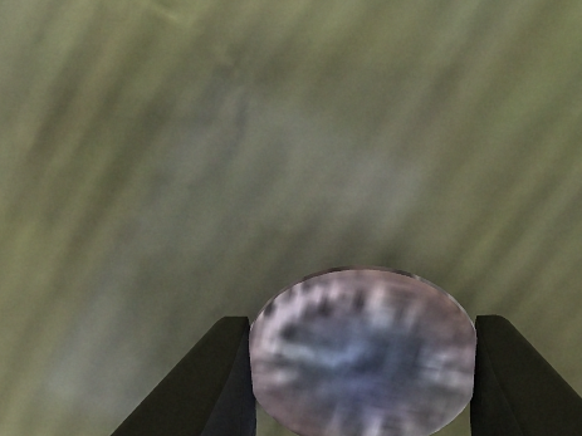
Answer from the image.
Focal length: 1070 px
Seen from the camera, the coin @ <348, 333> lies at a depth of 11.1 centimetres.
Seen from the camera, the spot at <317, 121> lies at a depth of 12.6 centimetres.
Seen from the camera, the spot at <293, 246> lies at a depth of 13.7 centimetres.
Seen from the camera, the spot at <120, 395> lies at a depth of 15.4 centimetres.
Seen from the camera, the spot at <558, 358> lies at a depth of 14.6 centimetres.
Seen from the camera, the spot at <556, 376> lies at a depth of 9.3 centimetres.
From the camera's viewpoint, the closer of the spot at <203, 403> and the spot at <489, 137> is the spot at <203, 403>.
